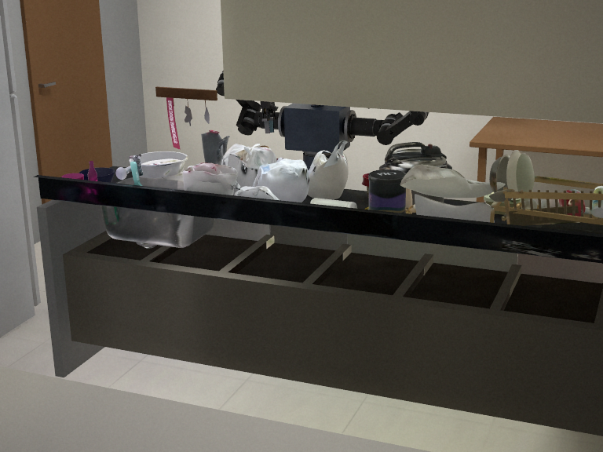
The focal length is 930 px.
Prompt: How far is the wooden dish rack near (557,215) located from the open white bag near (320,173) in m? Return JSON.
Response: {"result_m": 1.04}

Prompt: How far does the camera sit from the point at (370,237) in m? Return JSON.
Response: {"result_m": 4.20}

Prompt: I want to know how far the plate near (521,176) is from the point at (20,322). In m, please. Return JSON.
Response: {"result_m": 2.85}

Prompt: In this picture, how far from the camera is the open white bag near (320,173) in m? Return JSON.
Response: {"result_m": 4.00}

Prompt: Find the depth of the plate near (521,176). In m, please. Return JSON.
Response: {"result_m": 3.40}

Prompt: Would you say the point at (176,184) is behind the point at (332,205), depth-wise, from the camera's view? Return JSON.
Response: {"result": true}

